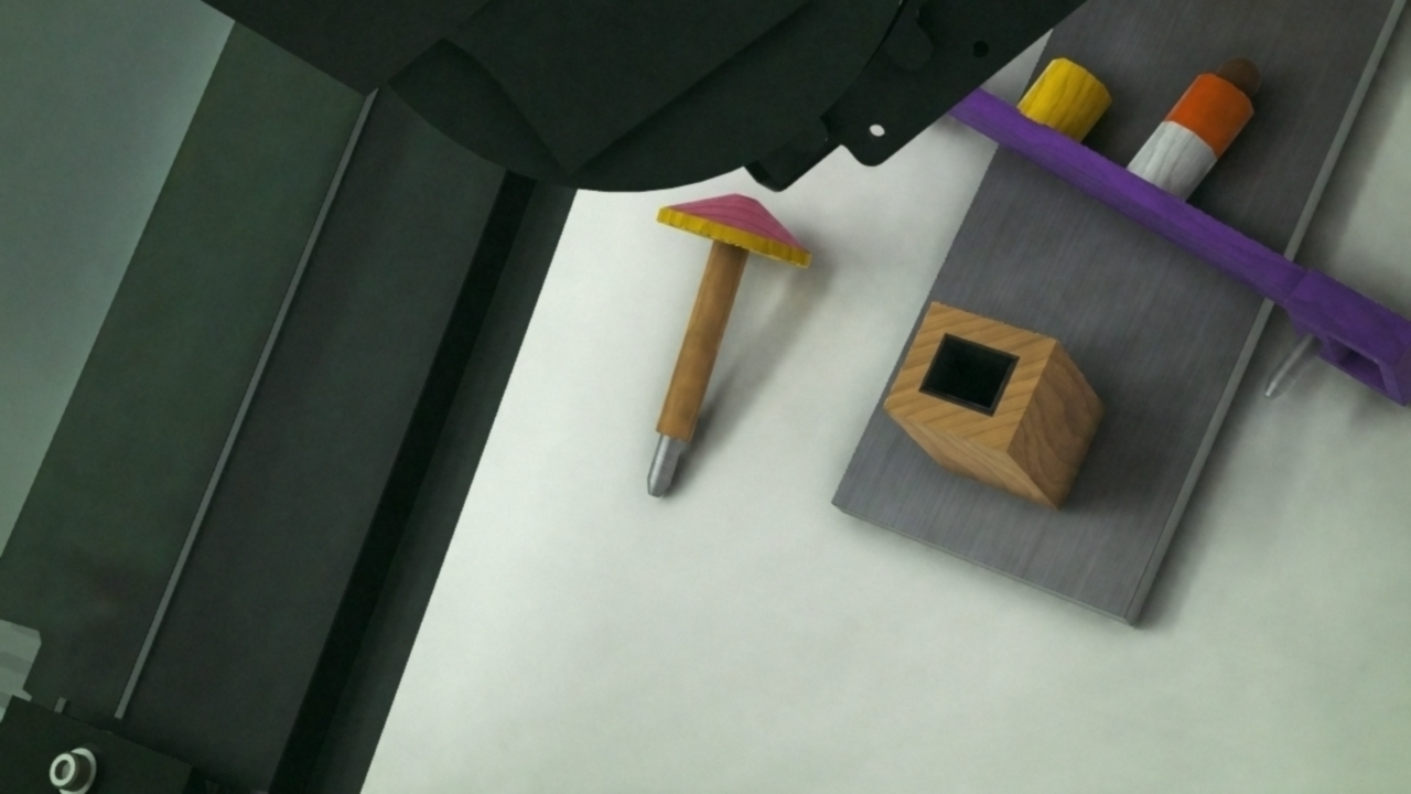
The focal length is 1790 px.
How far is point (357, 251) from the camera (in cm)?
52.9
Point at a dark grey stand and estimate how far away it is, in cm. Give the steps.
Location: (1081, 396)
Edge pixels: (980, 566), (1140, 225)
Size in the image = √((1140 − 980)² + (566 − 225)²) = 377 px
Real size ≈ 8.8 cm
Depth = focal length × real size / size in the image = 1790 × 8.8 / 377 = 41.8 cm
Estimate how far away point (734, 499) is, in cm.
44.6
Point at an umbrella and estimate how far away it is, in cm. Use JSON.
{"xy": [724, 267], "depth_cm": 44.5}
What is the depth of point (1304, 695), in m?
0.371
